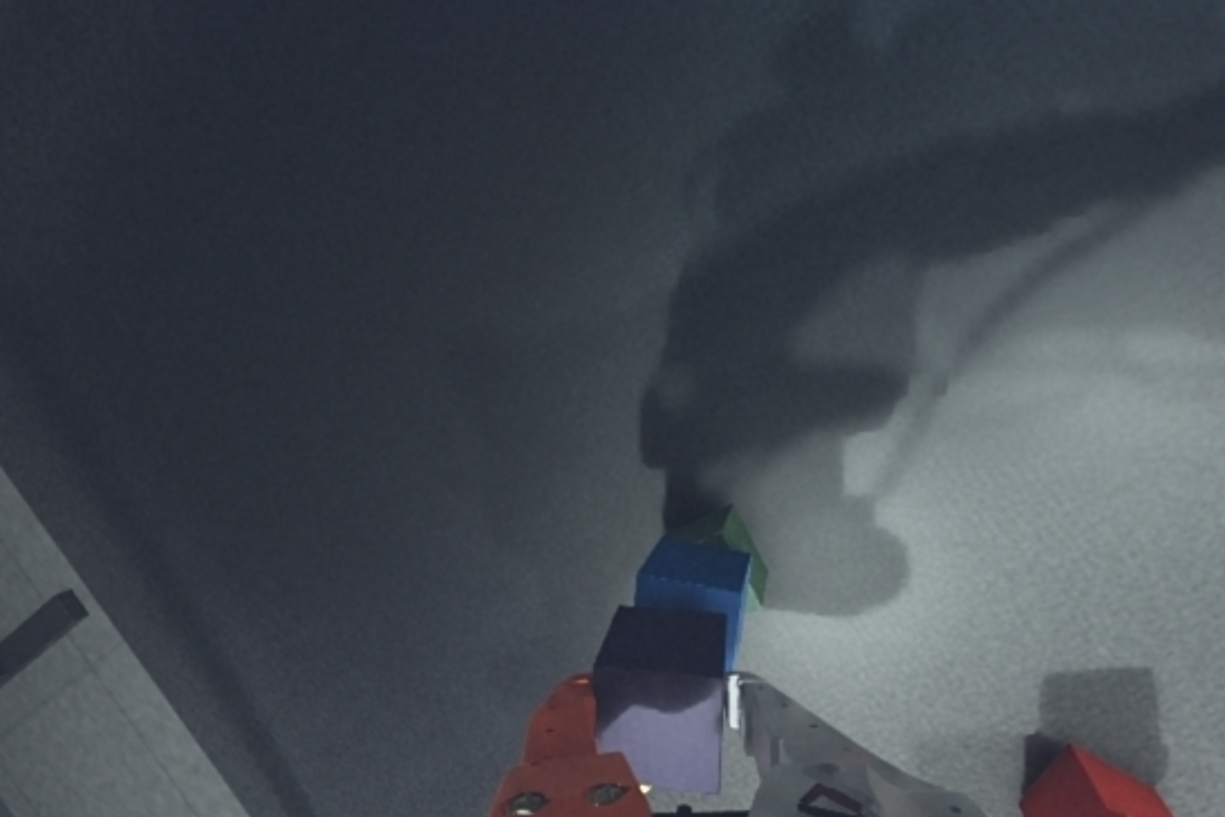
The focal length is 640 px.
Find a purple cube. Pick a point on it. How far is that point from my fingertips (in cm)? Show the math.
Where the fingertips would meet: pixel (668, 686), depth ~ 15.7 cm
Purple cube: pixel (639, 686), depth ~ 13.7 cm
Ahead = object depth - fingertip depth = 13.7 - 15.7 = -2.0 cm
Right of the fingertips ~ -0.7 cm
Down from the fingertips ~ -0.7 cm
Total distance = sqrt(ahead**2 + right**2 + down**2) = sqrt((-2.0)**2 + (-0.7)**2 + (-0.7)**2) = 2.2 cm
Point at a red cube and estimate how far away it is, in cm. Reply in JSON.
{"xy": [1055, 813], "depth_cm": 20.6}
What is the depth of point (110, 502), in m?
0.307
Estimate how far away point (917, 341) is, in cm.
20.2
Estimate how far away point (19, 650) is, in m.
1.458
